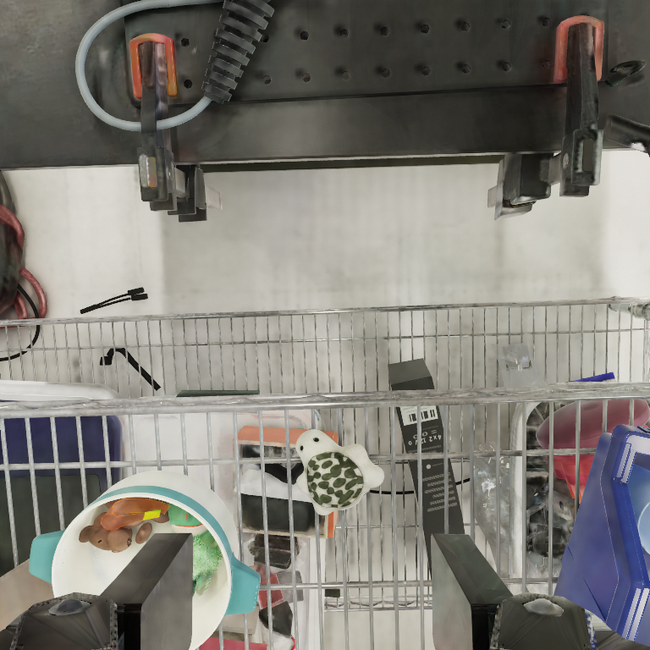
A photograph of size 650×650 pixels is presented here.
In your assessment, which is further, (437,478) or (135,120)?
(437,478)

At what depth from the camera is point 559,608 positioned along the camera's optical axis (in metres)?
0.083

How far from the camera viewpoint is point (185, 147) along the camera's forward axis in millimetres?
432

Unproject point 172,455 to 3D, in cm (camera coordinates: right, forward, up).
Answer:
(-22.1, 93.3, -18.9)

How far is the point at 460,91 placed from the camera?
1.381ft

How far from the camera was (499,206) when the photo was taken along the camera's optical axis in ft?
1.606

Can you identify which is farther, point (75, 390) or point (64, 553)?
point (75, 390)

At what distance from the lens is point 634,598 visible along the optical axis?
1.181 feet

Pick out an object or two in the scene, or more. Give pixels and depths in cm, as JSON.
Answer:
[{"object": "toy turtle", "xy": [328, 461], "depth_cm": 47.0}]

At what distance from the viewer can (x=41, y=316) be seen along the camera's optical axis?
1203 mm

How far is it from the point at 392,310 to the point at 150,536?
0.644m

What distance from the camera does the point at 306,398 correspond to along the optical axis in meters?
0.504

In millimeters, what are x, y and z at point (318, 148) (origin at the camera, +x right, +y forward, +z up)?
(-4, 430, 118)

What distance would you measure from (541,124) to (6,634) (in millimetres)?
422

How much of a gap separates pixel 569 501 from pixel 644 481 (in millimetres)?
594

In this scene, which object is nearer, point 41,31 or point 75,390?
point 41,31

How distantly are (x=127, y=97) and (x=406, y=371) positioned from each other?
68.2 centimetres

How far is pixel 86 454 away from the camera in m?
0.898
